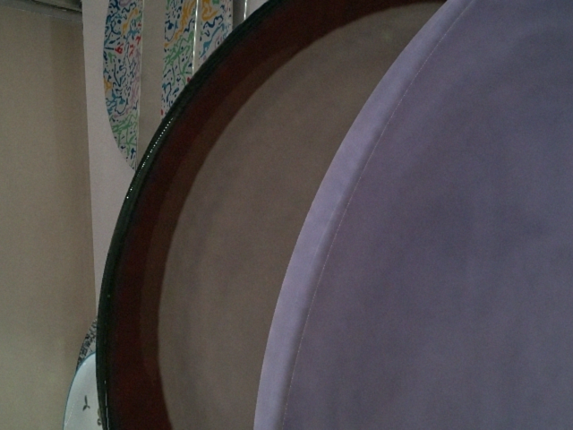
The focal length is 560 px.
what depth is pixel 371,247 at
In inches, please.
Somewhere near 4.3in.

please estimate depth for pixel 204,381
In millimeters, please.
Estimated at 150mm.

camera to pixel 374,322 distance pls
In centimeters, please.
That's 11.3cm.

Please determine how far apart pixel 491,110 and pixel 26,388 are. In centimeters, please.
Looks like 71.7cm.

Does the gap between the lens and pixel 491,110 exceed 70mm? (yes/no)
Yes

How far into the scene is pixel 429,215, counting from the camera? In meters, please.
Roughly 0.116m from the viewpoint.

